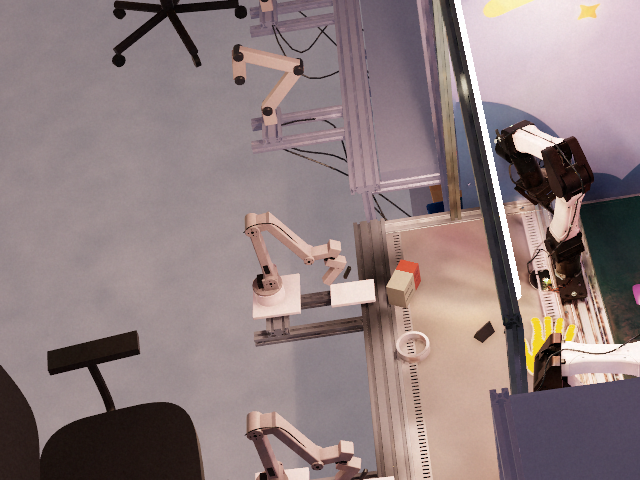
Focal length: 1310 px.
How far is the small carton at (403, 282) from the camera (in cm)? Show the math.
Actual span ≈ 12.6 cm
Edge pixels: (393, 304), (413, 263)
Span in the image = √((413 - 393)² + (304 - 263)²) = 46 px
Distance from the camera = focal length · actual span / span in the image = 1310 · 12.6 / 46 = 358.8 cm
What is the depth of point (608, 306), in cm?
339.8
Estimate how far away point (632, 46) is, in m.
3.365
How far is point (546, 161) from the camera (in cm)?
317.7
